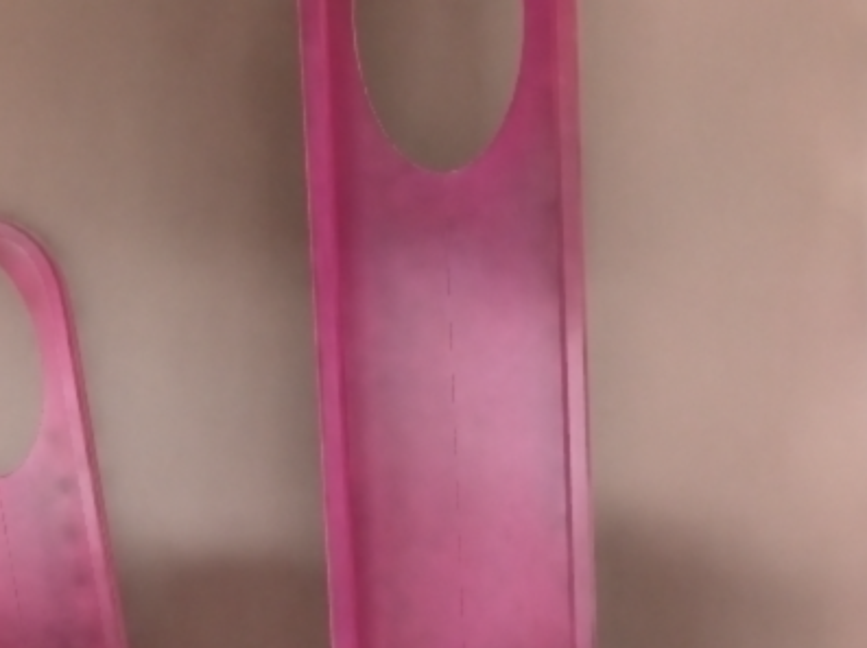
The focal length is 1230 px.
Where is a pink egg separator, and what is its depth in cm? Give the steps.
Location: (440, 568)
Edge pixels: (319, 417), (589, 408)
Size in the image = √((589 - 319)² + (417 - 408)²) = 270 px
True size ≈ 2.3 cm
Depth = focal length × true size / size in the image = 1230 × 2.3 / 270 = 10.5 cm
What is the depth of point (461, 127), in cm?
14.8
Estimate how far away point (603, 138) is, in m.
0.150
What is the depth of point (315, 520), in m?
0.151
